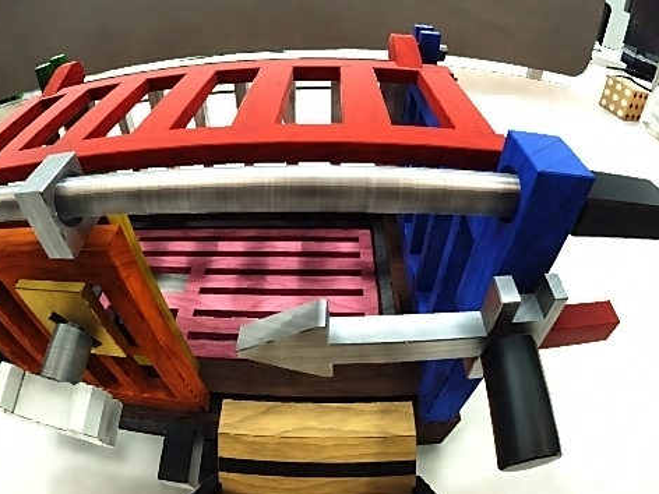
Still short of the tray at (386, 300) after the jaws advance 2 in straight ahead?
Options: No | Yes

Yes

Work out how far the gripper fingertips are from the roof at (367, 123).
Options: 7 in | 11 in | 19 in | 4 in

4 in

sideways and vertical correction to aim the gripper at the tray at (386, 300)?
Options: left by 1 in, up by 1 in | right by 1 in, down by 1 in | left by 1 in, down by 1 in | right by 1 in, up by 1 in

right by 1 in, up by 1 in

